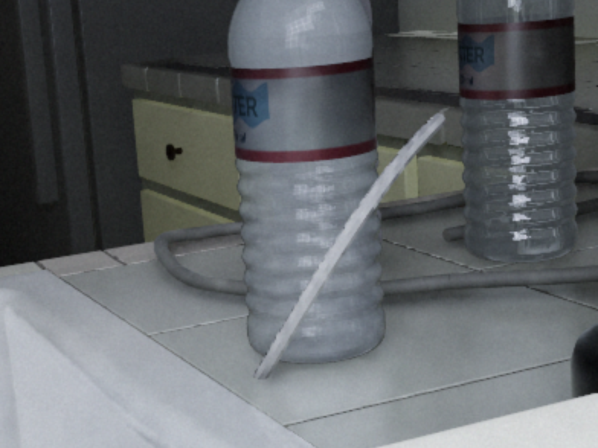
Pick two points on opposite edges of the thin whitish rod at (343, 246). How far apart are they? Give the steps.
Actual size ≈ 14.4 cm
Opposite edges: (253, 377), (436, 113)
Apparent size = √((436 − 253)² + (377 − 113)²) = 321 px
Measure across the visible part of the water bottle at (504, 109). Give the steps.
Actual size ≈ 6.0 cm
Opposite edges: (462, 110), (573, 108)
Apparent size = √((573 − 462)² + (110 − 108)²) = 111 px
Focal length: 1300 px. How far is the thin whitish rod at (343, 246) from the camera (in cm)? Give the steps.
Distance from the camera = focal length × actual size / apparent size = 1300 × 14.4 / 321 = 58.3 cm
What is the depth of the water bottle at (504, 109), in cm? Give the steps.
Distance from the camera = focal length × actual size / apparent size = 1300 × 6.0 / 111 = 70.3 cm
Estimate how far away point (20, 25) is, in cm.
235.6
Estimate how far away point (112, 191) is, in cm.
243.7
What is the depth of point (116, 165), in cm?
243.1
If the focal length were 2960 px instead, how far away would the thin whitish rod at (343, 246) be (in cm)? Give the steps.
Distance from the camera = focal length × actual size / apparent size = 2960 × 14.4 / 321 = 132.8 cm
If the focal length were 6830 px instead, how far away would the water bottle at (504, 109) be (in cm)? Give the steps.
Distance from the camera = focal length × actual size / apparent size = 6830 × 6.0 / 111 = 369.2 cm
